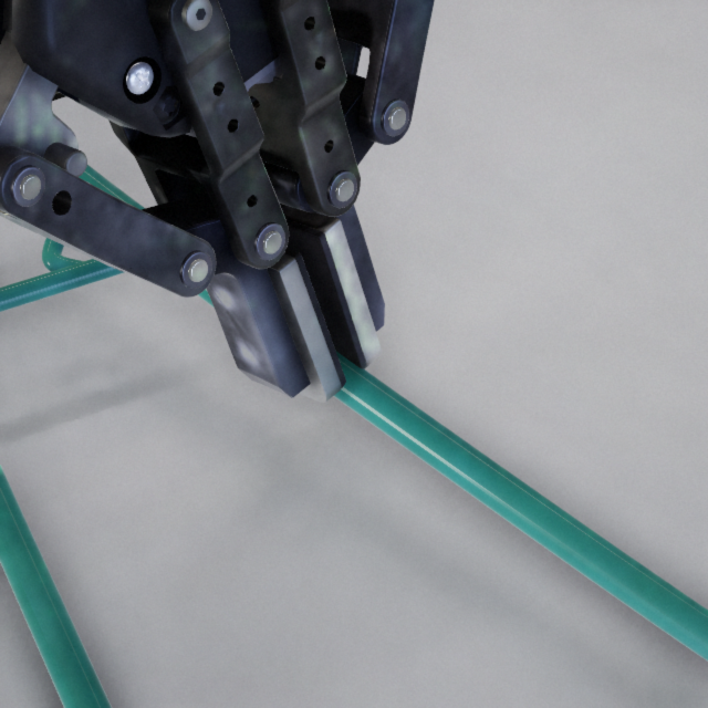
Range to the green coat hanger near (676, 613) in centimeters?
Answer:
54.7 cm
Range to pixel (521, 468) in centimeters?
Answer:
59.6 cm
Range to pixel (422, 233) in centimeters?
Answer:
64.9 cm
Range to pixel (335, 368) in centimeters?
Answer:
58.6 cm
Range to pixel (207, 231) in centimeters?
Answer:
55.6 cm
Range to pixel (555, 454) in centimeters?
Answer:
59.9 cm
which one closer to camera, pixel (462, 60) or pixel (668, 594)?
Answer:
Pixel (668, 594)
